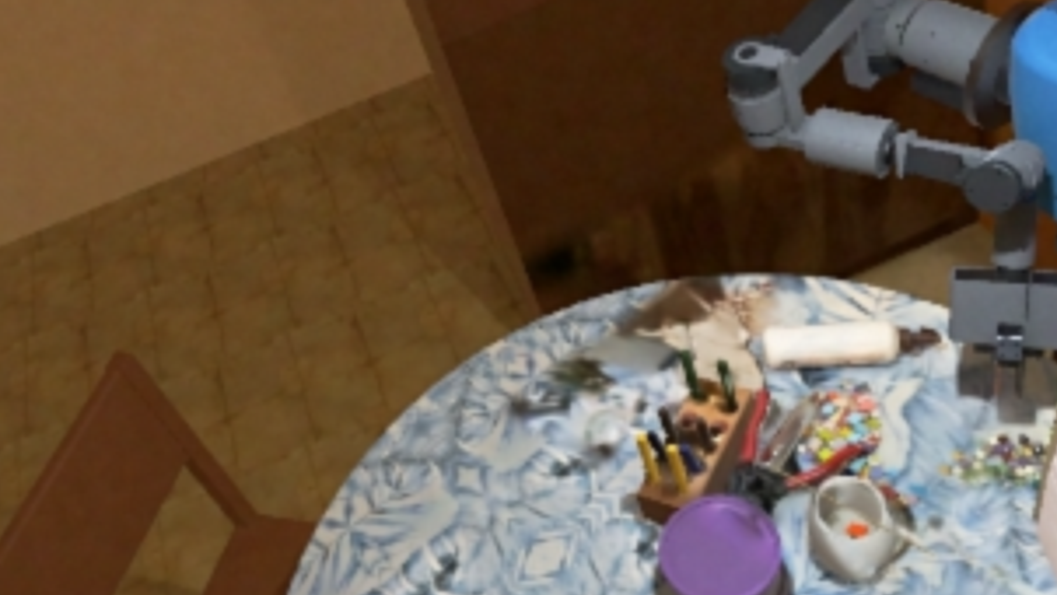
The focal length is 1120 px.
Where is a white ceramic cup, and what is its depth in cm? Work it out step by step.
Position in the image: (841, 547)
Edges: (819, 557), (881, 495)
Size in pixels = sqrt((881 - 819)^2 + (557 - 495)^2) = 88 px
Physical size ≈ 10.8 cm
Distance = focal length * physical size / size in pixels = 1120 * 10.8 / 88 = 137.5 cm
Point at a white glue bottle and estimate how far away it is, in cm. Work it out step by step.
Position in the image: (855, 348)
Edges: (763, 347), (899, 339)
Size in pixels = sqrt((899 - 763)^2 + (347 - 339)^2) = 136 px
Physical size ≈ 18.3 cm
Distance = focal length * physical size / size in pixels = 1120 * 18.3 / 136 = 150.7 cm
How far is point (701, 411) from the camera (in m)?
1.536
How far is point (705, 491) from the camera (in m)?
1.458
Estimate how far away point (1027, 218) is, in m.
1.306
